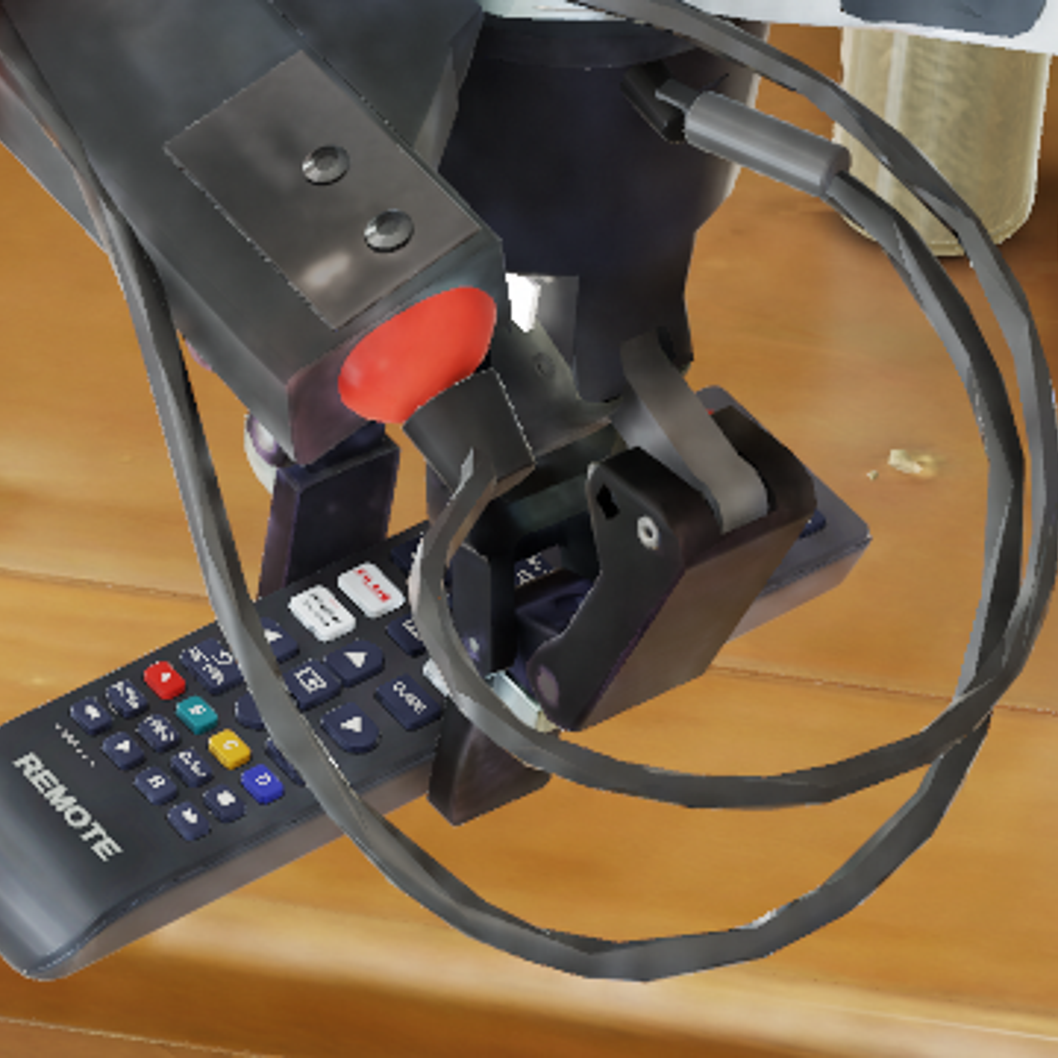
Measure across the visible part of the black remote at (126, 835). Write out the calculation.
Actual size ≈ 4.3 cm
Edges: (56, 697), (171, 922)
Apparent size = √((171 - 56)² + (922 - 697)²) = 253 px
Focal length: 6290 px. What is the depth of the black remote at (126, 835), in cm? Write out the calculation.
Depth = focal length × actual size / apparent size = 6290 × 4.3 / 253 = 106.9 cm
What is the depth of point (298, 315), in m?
0.852
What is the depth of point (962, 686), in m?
0.875
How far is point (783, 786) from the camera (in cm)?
82.4
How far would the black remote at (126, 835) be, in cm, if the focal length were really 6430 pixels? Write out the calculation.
Depth = focal length × actual size / apparent size = 6430 × 4.3 / 253 = 109.3 cm
